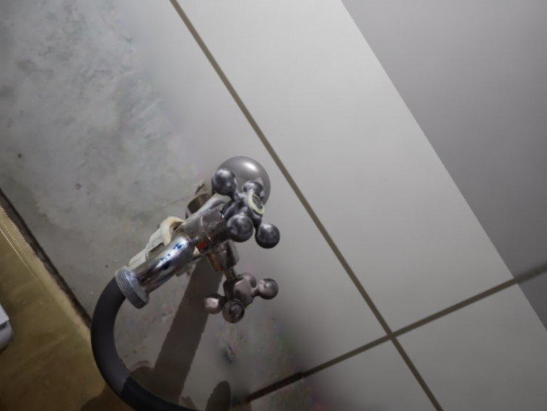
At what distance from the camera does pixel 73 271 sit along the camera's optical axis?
0.52 metres

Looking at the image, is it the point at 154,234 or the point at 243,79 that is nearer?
the point at 154,234

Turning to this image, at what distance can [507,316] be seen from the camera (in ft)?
1.33

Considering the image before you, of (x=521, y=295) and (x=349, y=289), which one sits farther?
(x=349, y=289)

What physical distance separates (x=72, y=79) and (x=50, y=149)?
7.2 cm

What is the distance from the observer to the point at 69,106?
0.47 meters

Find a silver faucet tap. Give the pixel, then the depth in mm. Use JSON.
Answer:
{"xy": [145, 277], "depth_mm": 297}

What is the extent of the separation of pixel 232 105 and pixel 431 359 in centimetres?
26.9

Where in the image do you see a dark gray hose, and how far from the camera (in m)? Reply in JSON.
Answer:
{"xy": [99, 323], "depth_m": 0.398}

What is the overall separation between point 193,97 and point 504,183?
25.3 cm

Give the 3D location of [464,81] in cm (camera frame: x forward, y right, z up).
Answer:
(37.1, 13.7, 8.9)

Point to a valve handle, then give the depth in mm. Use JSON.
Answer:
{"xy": [233, 300], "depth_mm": 360}

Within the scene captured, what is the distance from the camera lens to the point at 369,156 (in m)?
0.40

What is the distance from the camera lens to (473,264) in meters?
0.40

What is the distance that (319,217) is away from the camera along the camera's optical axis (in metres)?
0.43

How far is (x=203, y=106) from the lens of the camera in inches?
16.97

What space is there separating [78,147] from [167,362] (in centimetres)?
22.5

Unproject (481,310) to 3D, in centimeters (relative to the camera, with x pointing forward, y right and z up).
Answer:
(41.1, 16.6, -8.4)

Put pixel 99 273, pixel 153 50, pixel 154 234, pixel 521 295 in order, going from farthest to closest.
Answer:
pixel 99 273 > pixel 153 50 > pixel 521 295 > pixel 154 234

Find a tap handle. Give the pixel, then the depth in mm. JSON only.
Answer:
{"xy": [239, 217], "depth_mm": 292}

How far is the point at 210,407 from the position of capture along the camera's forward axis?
0.51 metres
